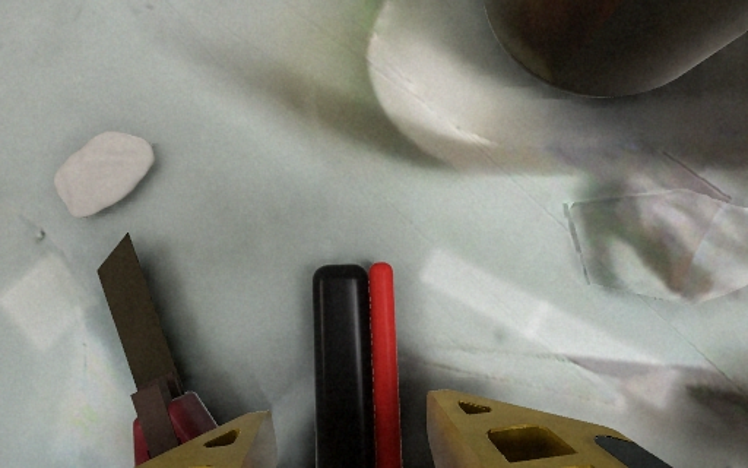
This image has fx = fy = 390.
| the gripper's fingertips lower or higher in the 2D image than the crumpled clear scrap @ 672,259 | Lower |
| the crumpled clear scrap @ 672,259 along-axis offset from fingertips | 0.3 inches |
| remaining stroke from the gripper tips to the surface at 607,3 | 0.5 inches |
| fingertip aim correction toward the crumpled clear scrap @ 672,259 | Right by 3.1 inches, up by 1.3 inches |
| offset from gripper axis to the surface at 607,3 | Right by 2.0 inches, up by 3.4 inches |
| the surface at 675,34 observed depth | 3.0 inches |
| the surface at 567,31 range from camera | 3.4 inches |
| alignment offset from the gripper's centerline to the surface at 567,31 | Right by 2.0 inches, up by 3.3 inches |
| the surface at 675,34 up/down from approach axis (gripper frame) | Up by 3.2 inches |
